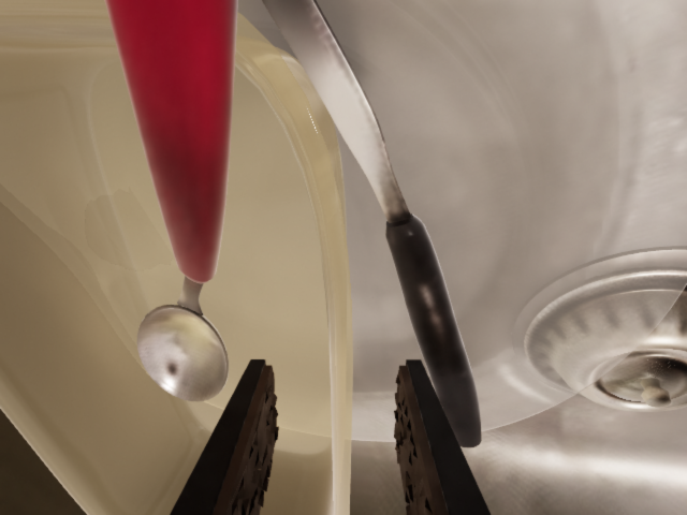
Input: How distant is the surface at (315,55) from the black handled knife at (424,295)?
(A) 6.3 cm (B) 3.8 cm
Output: (A) 6.3 cm
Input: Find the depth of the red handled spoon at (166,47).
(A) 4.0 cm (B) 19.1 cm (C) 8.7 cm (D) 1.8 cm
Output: (A) 4.0 cm
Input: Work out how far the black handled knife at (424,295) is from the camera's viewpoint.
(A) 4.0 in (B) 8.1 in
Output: (A) 4.0 in
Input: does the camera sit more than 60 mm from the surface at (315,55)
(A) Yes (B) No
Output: (A) Yes
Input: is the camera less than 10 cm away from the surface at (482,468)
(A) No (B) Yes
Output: (A) No
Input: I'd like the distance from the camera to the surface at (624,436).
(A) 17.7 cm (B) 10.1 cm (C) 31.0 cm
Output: (A) 17.7 cm
